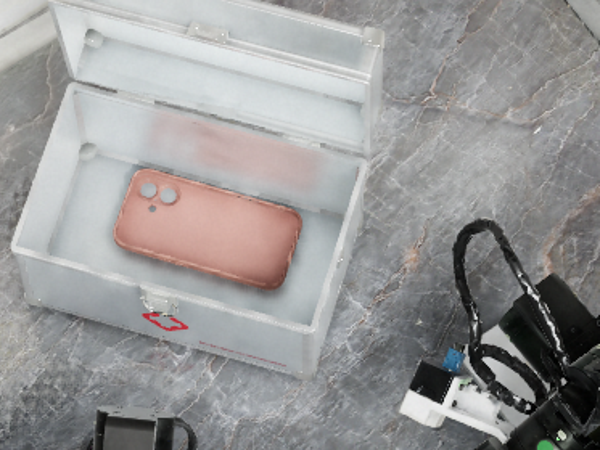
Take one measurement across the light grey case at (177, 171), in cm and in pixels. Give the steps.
Actual size: about 26.3 cm
Opposite edges: (45, 148), (363, 204)
Apparent size = sqrt((363 - 45)^2 + (204 - 148)^2) = 323 px
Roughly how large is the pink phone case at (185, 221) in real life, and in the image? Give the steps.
Actual size: about 15.2 cm
Opposite edges: (122, 204), (294, 253)
Apparent size = sqrt((294 - 122)^2 + (253 - 204)^2) = 179 px
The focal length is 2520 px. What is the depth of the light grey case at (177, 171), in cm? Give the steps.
Depth = focal length * actual size / apparent size = 2520 * 26.3 / 323 = 205.2 cm
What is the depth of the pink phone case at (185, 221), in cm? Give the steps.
Depth = focal length * actual size / apparent size = 2520 * 15.2 / 179 = 214.0 cm
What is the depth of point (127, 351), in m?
2.10
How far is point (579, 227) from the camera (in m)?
2.12
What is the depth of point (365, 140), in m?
1.98
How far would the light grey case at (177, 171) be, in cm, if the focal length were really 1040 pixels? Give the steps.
Depth = focal length * actual size / apparent size = 1040 * 26.3 / 323 = 84.7 cm
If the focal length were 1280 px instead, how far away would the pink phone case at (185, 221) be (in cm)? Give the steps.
Depth = focal length * actual size / apparent size = 1280 * 15.2 / 179 = 108.7 cm
